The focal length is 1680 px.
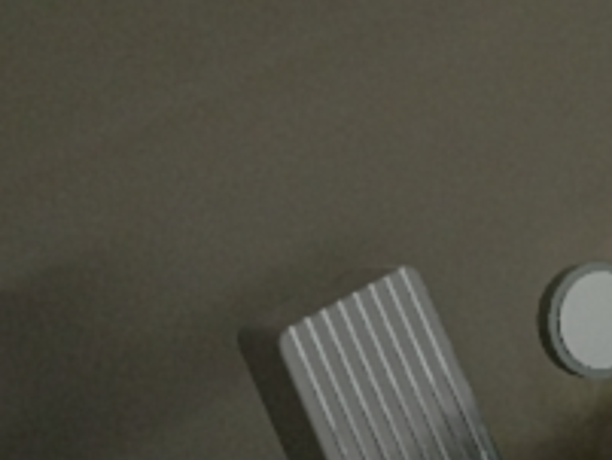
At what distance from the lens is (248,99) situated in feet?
3.759

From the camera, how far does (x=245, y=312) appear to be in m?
1.143

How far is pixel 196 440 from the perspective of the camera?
112.8cm

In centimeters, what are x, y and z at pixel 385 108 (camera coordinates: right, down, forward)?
(5.6, -8.6, 118.6)

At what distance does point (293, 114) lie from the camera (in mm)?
1159

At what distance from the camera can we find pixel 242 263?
1.142 metres

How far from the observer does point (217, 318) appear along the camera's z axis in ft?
3.723

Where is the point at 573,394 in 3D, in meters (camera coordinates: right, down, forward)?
(0.199, 0.122, 1.242)

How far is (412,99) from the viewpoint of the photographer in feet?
3.918

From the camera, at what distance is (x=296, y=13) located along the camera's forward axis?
1.161 meters

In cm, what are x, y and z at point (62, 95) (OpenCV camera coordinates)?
(-15.9, -8.7, 109.6)

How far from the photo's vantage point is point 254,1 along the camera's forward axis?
1.149 meters

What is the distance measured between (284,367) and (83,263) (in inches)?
14.85
